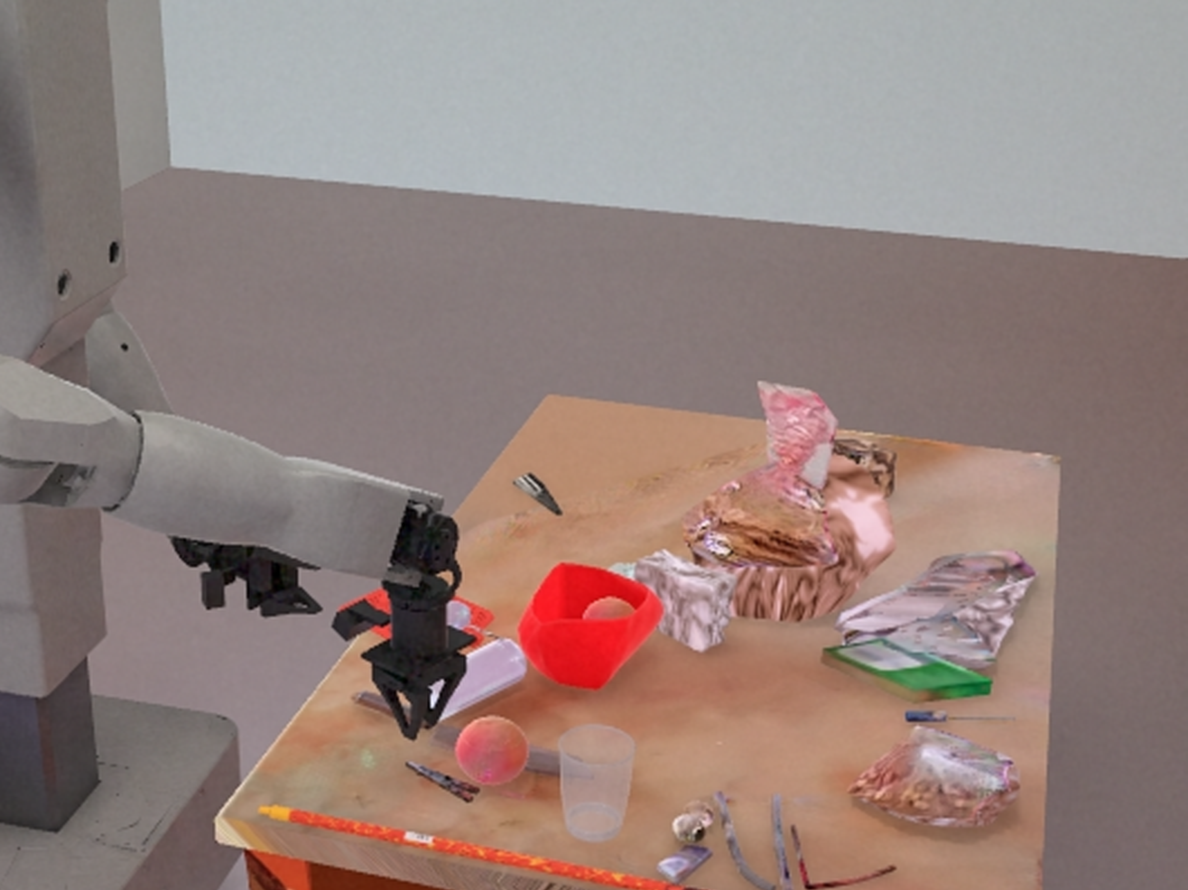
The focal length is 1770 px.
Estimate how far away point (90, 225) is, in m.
1.886
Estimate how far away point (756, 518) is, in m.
2.121
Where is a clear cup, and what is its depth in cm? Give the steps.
Position in the image: (581, 785)
Opposite edges: (597, 724), (597, 842)
Size in pixels = 842 - 724 = 118 px
True size: about 11.6 cm
Distance from the camera = focal length * true size / size in pixels = 1770 * 11.6 / 118 = 174.0 cm
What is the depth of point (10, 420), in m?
1.454
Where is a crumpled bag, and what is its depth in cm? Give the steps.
Position in the image: (704, 610)
Opposite edges: (668, 636), (693, 565)
Size in pixels = sqrt((693 - 668)^2 + (636 - 565)^2) = 75 px
True size: about 9.2 cm
Distance from the camera = focal length * true size / size in pixels = 1770 * 9.2 / 75 = 217.1 cm
